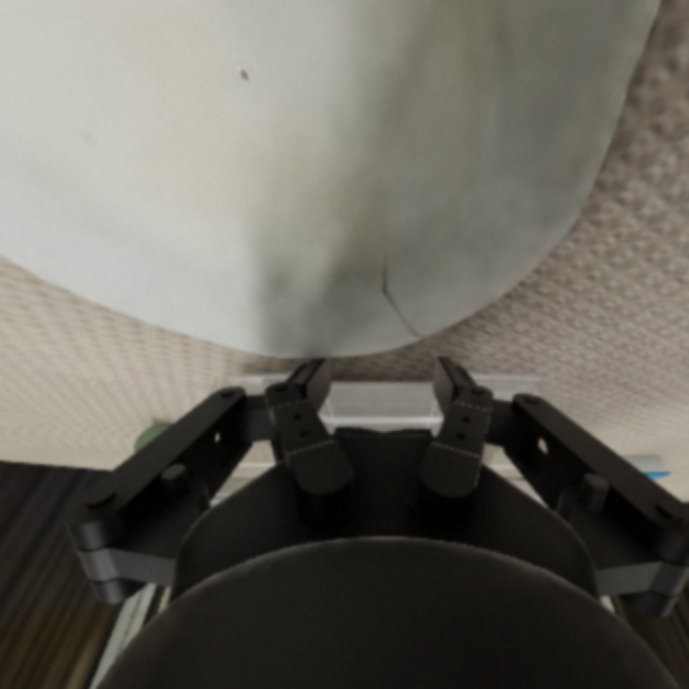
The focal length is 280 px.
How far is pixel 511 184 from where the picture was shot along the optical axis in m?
0.075

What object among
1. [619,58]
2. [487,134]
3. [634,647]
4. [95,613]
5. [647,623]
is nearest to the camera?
[634,647]

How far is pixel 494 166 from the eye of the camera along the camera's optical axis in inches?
2.93

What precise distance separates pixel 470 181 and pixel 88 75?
0.336 ft

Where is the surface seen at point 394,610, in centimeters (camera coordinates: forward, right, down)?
(2.3, 0.5, 2.2)

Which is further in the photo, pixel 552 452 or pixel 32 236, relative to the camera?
pixel 32 236

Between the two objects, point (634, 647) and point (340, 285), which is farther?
point (340, 285)

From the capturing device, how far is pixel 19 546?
1.853 ft

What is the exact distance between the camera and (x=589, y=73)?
5.1 centimetres

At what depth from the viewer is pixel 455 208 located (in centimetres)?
8.7

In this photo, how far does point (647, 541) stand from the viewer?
0.051m

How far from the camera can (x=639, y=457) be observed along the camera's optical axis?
0.885 ft

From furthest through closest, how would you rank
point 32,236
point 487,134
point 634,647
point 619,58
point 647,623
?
point 647,623, point 32,236, point 487,134, point 619,58, point 634,647

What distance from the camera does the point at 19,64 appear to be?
0.078 m

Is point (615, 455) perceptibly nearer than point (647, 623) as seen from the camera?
Yes

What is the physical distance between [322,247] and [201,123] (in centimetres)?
4.7

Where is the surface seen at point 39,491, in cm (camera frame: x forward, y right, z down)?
(60.8, -54.0, 26.9)

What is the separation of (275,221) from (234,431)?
0.258 ft

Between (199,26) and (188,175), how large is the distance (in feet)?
0.118

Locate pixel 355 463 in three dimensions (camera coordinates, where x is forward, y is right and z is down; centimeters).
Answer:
(7.5, 0.5, 3.1)

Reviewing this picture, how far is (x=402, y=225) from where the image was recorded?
0.096 m

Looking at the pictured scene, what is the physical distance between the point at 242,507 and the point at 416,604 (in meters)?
0.052
